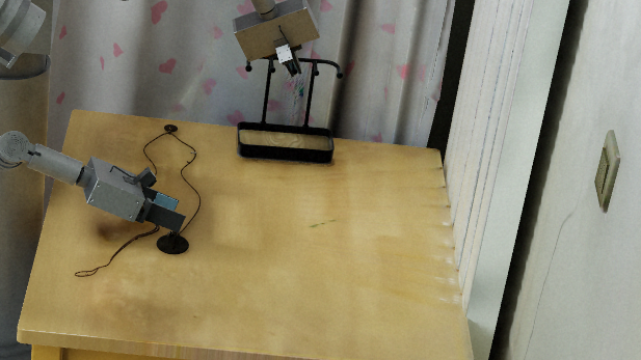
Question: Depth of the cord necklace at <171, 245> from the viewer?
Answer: 3.11 metres

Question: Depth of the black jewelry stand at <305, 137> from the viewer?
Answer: 3.50 metres

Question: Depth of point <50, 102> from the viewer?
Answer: 3.64 metres

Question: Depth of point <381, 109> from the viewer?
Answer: 3.63 metres

